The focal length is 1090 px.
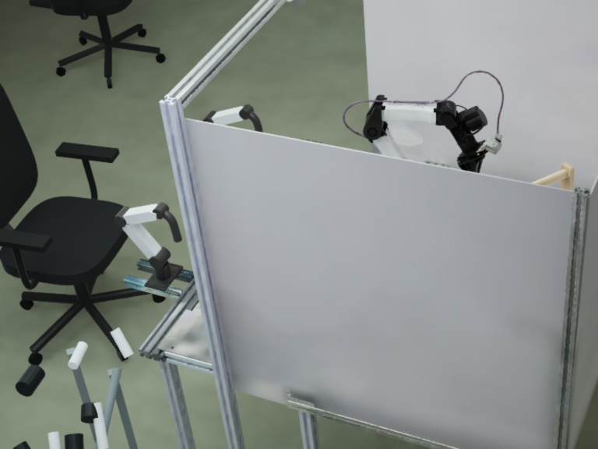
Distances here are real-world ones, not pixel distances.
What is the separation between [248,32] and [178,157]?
17.62 inches

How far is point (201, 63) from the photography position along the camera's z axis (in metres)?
2.835

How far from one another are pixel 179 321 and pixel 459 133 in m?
1.109

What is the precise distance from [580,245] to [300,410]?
1173 mm

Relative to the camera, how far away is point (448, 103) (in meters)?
3.594

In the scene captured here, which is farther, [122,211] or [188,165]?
[122,211]

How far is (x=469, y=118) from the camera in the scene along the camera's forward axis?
3.578 meters

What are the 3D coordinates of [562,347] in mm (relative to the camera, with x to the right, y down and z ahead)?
(643, 299, 2658)

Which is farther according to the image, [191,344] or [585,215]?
[191,344]

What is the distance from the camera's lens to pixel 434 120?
3.586m

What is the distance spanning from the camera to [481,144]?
363.2 centimetres

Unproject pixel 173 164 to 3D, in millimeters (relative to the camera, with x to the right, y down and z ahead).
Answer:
(-325, -156, 2815)

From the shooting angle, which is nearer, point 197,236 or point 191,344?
point 197,236

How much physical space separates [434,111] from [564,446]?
1.206 meters

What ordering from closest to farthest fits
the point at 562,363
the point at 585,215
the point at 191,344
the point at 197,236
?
the point at 585,215 → the point at 562,363 → the point at 197,236 → the point at 191,344

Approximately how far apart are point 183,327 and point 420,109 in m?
1.049

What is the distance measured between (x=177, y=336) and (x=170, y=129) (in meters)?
0.940

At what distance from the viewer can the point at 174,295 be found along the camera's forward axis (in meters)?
3.646

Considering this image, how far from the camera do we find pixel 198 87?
2790 mm

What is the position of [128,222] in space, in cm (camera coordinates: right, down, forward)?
(-55.9, -0.6, 357.9)

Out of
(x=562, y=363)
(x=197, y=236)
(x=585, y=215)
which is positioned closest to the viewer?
(x=585, y=215)

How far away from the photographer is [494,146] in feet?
11.691

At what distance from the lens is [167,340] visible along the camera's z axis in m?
3.469
